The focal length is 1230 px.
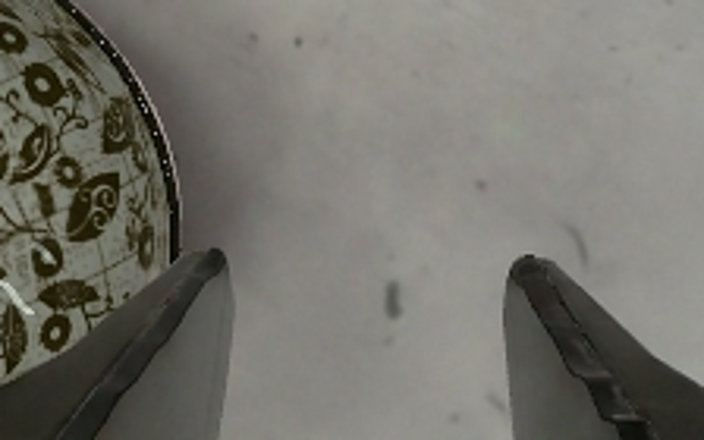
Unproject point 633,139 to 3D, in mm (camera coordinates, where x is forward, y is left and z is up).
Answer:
(282, -64, 18)

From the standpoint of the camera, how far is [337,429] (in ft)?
0.998

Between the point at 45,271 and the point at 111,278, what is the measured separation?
20 millimetres

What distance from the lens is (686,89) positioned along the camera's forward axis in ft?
0.915

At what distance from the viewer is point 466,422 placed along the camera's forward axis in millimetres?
299

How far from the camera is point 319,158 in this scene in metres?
0.293

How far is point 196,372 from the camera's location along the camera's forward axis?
0.129 meters

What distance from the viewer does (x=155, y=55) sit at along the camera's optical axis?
0.965ft

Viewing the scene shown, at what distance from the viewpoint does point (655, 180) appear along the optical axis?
28.3 cm

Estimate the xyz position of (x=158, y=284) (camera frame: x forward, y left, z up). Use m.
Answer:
(0.131, 0.021, -0.007)

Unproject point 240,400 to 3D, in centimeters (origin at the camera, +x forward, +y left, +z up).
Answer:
(30.6, 2.8, -4.5)

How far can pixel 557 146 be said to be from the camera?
28.5 cm

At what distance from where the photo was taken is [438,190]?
29.0 cm

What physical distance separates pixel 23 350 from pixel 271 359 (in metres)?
0.059
